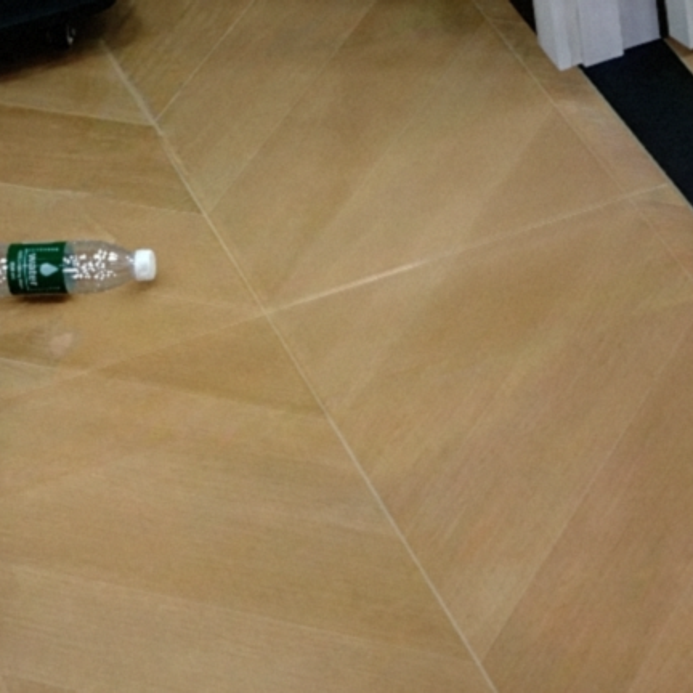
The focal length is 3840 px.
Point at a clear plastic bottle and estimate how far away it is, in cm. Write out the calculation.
Pixel: (84, 257)
Edge pixels: (57, 240), (59, 294)
Size in the image = sqrt((59 - 57)^2 + (294 - 240)^2) = 54 px
True size: about 5.6 cm
Distance = focal length * true size / size in the image = 3840 * 5.6 / 54 = 398.2 cm
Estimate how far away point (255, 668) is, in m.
3.503
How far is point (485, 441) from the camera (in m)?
3.708
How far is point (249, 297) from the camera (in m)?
3.963
